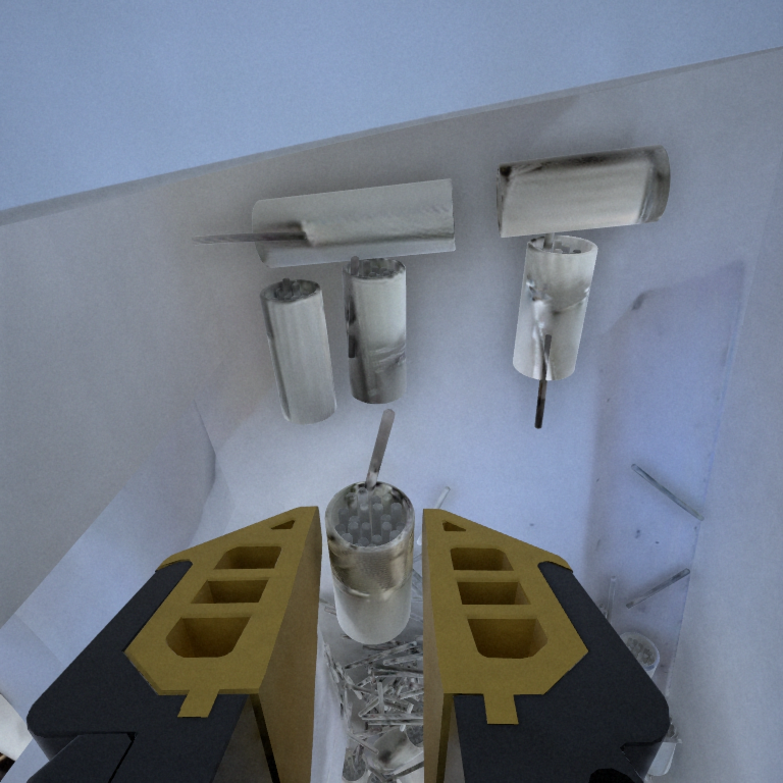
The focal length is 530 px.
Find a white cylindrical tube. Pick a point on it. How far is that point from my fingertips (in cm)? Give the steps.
Where the fingertips would meet: at (371, 529), depth: about 12.9 cm
White cylindrical tube: at (368, 604), depth: about 12.6 cm
Ahead = object depth - fingertip depth = 12.6 - 12.9 = -0.3 cm
Right of the fingertips: about -0.1 cm
Down from the fingertips: about 1.7 cm
Distance = sqrt(ahead^2 + right^2 + down^2) = sqrt((-0.3)^2 + (-0.1)^2 + 1.7^2) = 1.7 cm
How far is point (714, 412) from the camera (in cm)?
20.8
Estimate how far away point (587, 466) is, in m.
0.216
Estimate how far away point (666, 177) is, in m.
0.138
